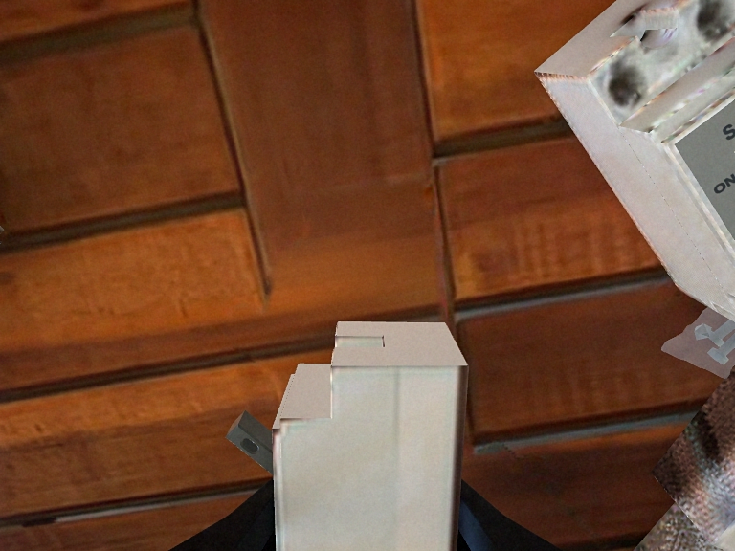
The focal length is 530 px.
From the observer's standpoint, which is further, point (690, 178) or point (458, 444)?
point (458, 444)

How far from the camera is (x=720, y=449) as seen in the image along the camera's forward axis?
0.166 meters

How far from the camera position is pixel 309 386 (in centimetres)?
14.5

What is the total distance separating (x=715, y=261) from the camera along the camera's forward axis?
0.124 m

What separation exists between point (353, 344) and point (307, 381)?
0.017 meters

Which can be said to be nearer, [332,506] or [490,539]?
[490,539]

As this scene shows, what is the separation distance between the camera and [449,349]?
0.134 m

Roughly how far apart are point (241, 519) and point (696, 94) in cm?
13.2

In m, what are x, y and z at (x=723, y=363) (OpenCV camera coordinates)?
(0.111, 0.028, 0.165)

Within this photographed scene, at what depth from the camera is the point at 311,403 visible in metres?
0.135

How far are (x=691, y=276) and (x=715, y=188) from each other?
46mm

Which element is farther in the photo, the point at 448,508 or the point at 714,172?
the point at 448,508

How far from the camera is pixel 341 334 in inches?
5.73

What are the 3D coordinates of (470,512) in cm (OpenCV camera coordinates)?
(2.4, 5.6, 12.5)

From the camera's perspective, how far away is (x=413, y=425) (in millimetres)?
128

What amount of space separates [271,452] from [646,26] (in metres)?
0.143

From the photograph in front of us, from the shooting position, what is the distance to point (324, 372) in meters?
0.154

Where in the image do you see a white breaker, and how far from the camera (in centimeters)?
[393,486], 13.3 centimeters
